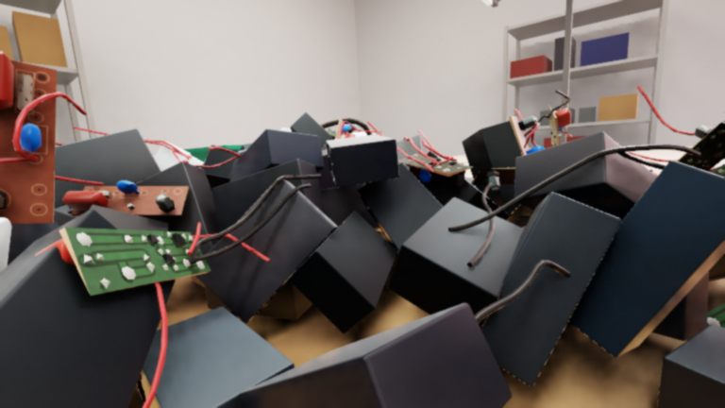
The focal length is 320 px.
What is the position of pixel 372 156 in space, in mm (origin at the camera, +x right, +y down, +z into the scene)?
(4, -20, 136)

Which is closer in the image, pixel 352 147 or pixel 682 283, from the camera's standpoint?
pixel 682 283

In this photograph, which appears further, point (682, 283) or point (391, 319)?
point (391, 319)

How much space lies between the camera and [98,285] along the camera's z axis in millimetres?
66

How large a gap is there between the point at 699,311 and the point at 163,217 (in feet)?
0.672

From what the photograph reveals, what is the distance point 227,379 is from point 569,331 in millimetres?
117

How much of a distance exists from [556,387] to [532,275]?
1.66 inches

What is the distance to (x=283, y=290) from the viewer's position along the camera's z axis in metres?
0.134

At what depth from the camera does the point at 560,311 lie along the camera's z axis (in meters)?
0.080

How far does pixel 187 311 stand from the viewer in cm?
15.1

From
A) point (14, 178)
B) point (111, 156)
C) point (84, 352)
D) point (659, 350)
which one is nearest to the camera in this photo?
point (84, 352)

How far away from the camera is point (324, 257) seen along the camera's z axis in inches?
4.27

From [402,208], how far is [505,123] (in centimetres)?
7.1

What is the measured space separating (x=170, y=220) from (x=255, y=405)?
0.371 ft

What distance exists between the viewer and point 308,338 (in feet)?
0.405

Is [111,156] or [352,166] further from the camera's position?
[111,156]

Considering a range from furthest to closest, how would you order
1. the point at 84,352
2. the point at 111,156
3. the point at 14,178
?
1. the point at 111,156
2. the point at 14,178
3. the point at 84,352

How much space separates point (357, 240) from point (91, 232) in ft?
0.278

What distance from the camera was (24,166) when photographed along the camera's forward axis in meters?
0.087

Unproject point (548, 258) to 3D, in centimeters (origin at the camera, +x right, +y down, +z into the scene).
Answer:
(4.8, 1.4, 8.3)

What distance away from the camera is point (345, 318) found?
0.112 m

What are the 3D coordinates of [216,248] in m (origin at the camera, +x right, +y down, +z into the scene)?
(-0.053, 0.016, 0.118)

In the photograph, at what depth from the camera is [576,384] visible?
9.3 centimetres
